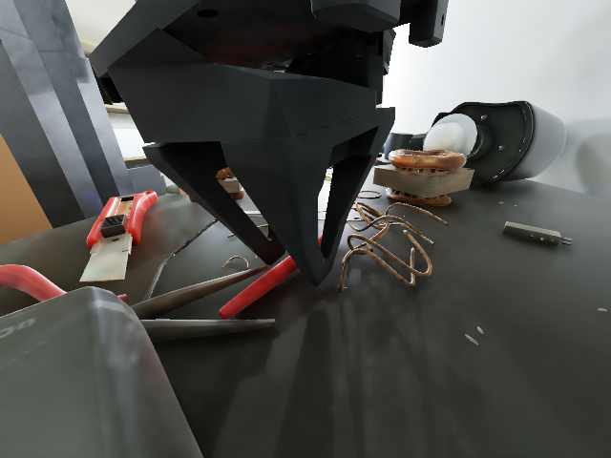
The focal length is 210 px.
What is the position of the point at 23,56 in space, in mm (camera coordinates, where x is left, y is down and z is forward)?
(437, -267, 328)

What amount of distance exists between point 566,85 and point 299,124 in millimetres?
501

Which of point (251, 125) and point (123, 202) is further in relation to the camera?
point (123, 202)

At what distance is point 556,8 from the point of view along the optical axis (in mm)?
334

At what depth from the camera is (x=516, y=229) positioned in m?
0.15

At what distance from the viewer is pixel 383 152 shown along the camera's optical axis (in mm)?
523

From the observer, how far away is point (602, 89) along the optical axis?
0.853 ft

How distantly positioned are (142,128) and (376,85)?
0.08m

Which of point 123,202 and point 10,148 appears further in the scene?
point 10,148

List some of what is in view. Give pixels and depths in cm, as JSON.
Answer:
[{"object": "copper stator", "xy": [444, 168], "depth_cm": 20.4}, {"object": "white domed disc", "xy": [447, 134], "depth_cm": 24.1}, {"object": "small grey electronic component", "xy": [547, 239], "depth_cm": 14.5}, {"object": "red handled pliers", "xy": [223, 326], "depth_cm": 8.2}, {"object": "red test probe", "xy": [239, 301], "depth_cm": 9.2}, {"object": "red utility knife", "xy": [115, 240], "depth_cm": 14.3}]

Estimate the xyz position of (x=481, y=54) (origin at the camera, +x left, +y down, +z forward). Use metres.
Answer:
(-0.447, -0.442, 0.537)

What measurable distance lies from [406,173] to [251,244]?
0.599 feet

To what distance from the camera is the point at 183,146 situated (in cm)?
7.6

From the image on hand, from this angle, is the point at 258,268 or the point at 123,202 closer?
the point at 258,268

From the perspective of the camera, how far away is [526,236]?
0.15 m

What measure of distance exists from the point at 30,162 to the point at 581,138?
85.7 cm

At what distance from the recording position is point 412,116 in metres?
1.20

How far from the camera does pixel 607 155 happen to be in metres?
0.25
